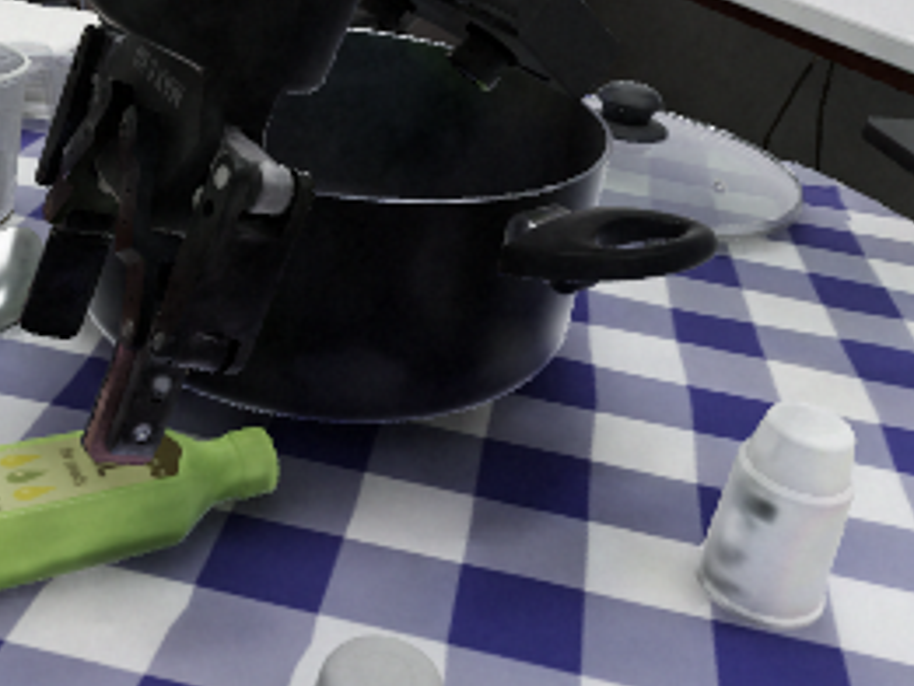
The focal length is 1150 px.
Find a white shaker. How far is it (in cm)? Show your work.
Pixel: (758, 540)
Edges: (746, 622), (818, 406)
Size in the image = √((818 - 746)² + (622 - 406)²) = 228 px
True size ≈ 7.9 cm
Depth = focal length × true size / size in the image = 1150 × 7.9 / 228 = 39.8 cm
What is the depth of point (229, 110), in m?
0.311
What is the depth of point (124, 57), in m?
0.360
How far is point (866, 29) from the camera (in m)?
1.314
